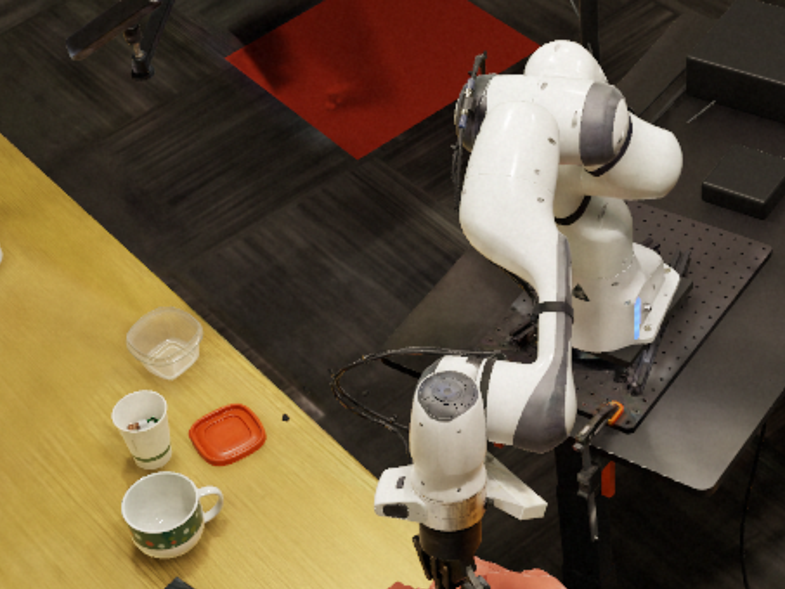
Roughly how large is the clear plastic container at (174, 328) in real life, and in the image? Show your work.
Actual span ≈ 12.0 cm
Opposite edges: (143, 317), (192, 365)
Span in pixels = √((192 − 143)² + (365 − 317)²) = 69 px
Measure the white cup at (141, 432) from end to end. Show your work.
Actual span ≈ 12.6 cm
Opposite edges: (137, 391), (146, 469)
Span in pixels = √((146 − 137)² + (469 − 391)²) = 79 px
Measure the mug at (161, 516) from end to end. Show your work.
Actual span ≈ 13.0 cm
Opposite edges: (138, 548), (189, 480)
Span in pixels = √((189 − 138)² + (548 − 480)²) = 85 px
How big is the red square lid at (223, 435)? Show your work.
Actual span ≈ 11.5 cm
Opposite edges: (195, 450), (258, 419)
Span in pixels = √((258 − 195)² + (450 − 419)²) = 70 px
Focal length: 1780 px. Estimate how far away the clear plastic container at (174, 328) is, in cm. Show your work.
Distance from the camera = focal length × actual span / span in pixels = 1780 × 12.0 / 69 = 309.6 cm
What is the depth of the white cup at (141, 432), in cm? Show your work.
Distance from the camera = focal length × actual span / span in pixels = 1780 × 12.6 / 79 = 283.9 cm
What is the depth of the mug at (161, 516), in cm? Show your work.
Distance from the camera = focal length × actual span / span in pixels = 1780 × 13.0 / 85 = 272.2 cm
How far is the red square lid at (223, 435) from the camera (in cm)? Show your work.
Distance from the camera = focal length × actual span / span in pixels = 1780 × 11.5 / 70 = 292.4 cm
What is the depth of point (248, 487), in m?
2.817
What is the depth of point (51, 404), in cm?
300.9
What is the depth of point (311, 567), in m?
2.691
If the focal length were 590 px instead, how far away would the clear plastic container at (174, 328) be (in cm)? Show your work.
Distance from the camera = focal length × actual span / span in pixels = 590 × 12.0 / 69 = 102.6 cm
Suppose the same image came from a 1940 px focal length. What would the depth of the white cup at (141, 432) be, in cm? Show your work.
Distance from the camera = focal length × actual span / span in pixels = 1940 × 12.6 / 79 = 309.4 cm
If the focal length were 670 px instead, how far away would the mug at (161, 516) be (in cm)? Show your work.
Distance from the camera = focal length × actual span / span in pixels = 670 × 13.0 / 85 = 102.5 cm
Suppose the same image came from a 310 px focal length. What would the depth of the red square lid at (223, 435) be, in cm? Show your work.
Distance from the camera = focal length × actual span / span in pixels = 310 × 11.5 / 70 = 50.9 cm
